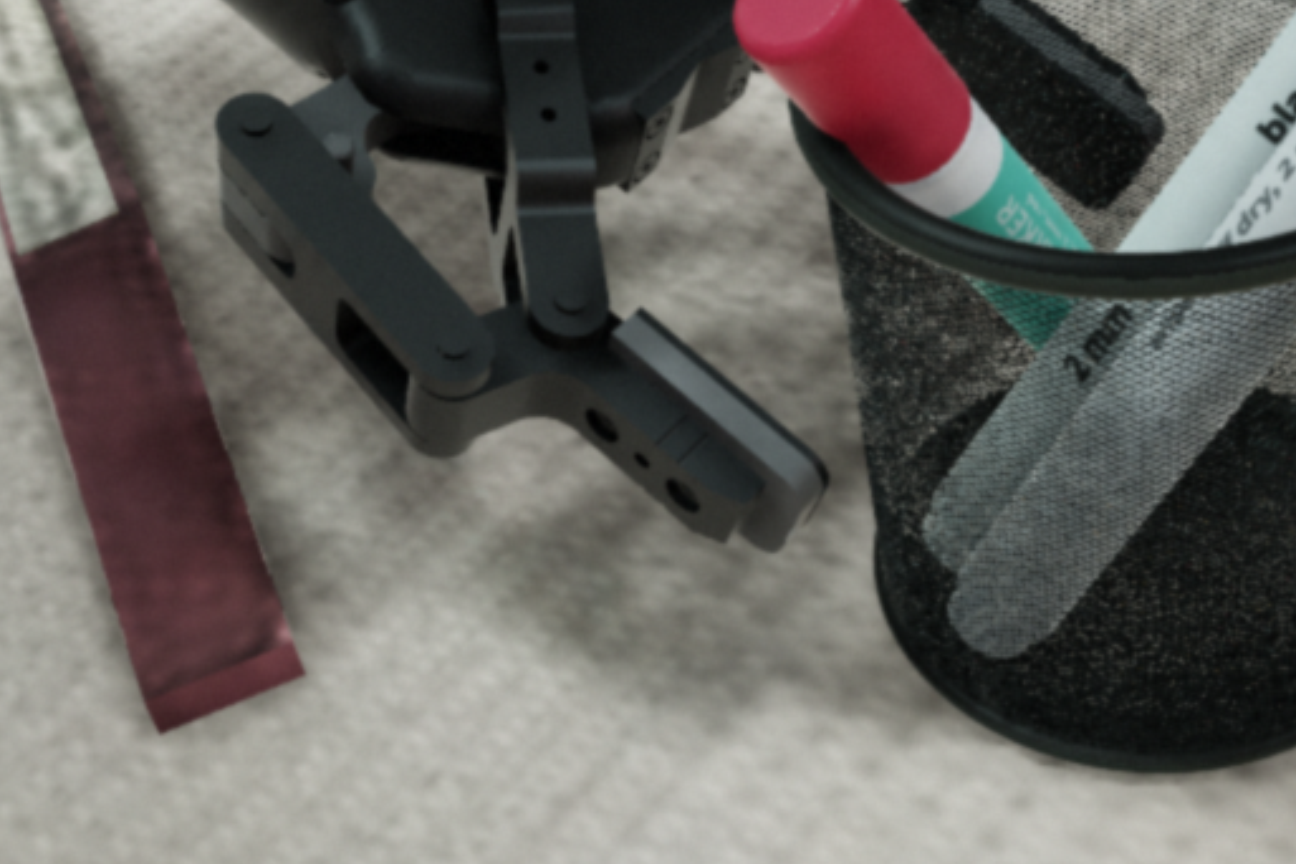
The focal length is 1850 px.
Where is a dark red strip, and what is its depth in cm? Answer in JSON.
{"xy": [82, 286], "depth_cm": 39.5}
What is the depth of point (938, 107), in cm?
23.2
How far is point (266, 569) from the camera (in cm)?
32.7
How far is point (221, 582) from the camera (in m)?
0.33
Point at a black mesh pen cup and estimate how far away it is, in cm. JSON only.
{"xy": [1186, 716], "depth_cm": 27.8}
